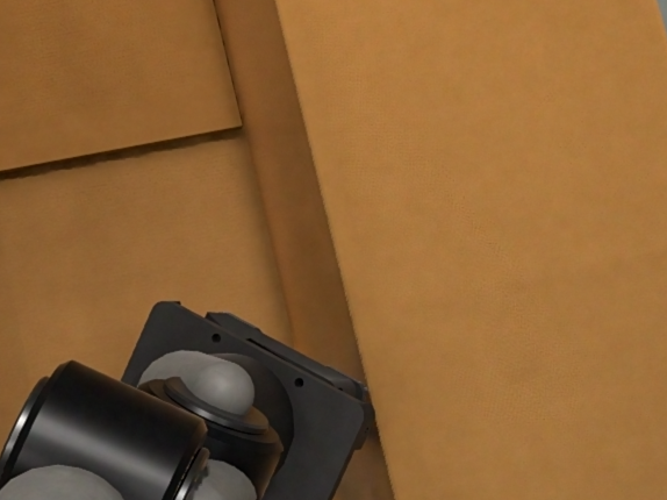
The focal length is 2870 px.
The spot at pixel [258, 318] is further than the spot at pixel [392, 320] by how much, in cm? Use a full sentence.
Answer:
The additional distance from the camera to the spot at pixel [258, 318], beyond the spot at pixel [392, 320], is 27cm.
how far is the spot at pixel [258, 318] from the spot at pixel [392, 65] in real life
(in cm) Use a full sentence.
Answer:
The straight-line distance between the spot at pixel [392, 65] and the spot at pixel [258, 318] is 26cm.
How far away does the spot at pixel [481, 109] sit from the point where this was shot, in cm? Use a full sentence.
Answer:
The estimated depth of the spot at pixel [481, 109] from the camera is 124cm.
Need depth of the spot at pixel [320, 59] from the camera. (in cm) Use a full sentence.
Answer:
The spot at pixel [320, 59] lies at roughly 125cm from the camera.
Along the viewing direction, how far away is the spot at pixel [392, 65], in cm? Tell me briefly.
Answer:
The spot at pixel [392, 65] is at a depth of 125cm.
